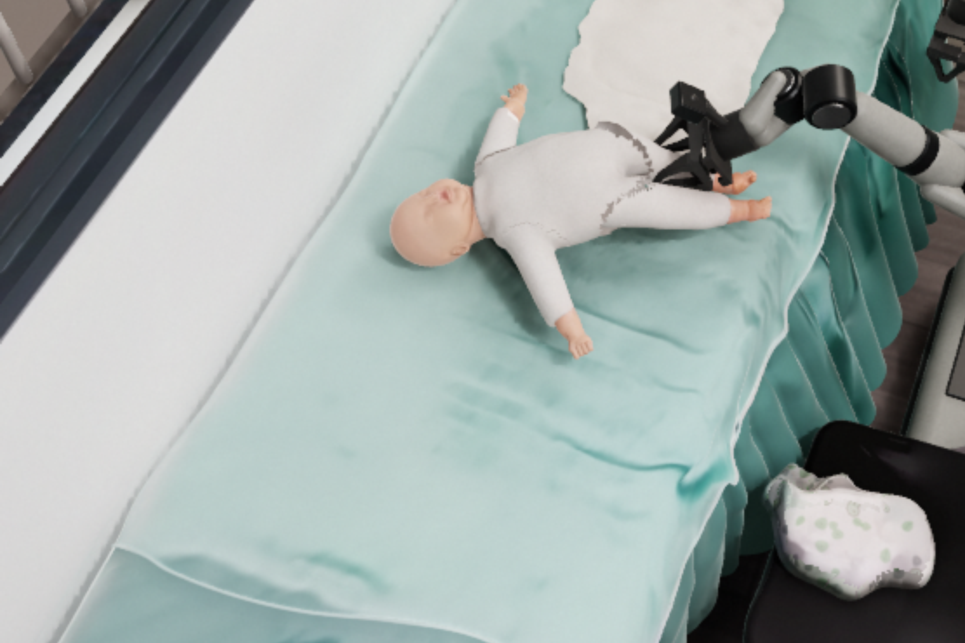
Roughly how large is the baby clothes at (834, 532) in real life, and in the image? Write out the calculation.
Actual size: about 23.4 cm
Endpoints: (765, 506), (931, 570)
Apparent size = sqrt((931 - 765)^2 + (570 - 506)^2) = 178 px
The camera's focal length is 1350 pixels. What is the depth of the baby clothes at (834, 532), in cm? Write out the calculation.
Depth = focal length * actual size / apparent size = 1350 * 23.4 / 178 = 177.5 cm
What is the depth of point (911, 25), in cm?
225.0
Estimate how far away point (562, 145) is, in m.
1.717
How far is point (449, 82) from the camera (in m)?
1.970
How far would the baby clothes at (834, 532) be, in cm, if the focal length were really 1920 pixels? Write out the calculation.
Depth = focal length * actual size / apparent size = 1920 * 23.4 / 178 = 252.4 cm
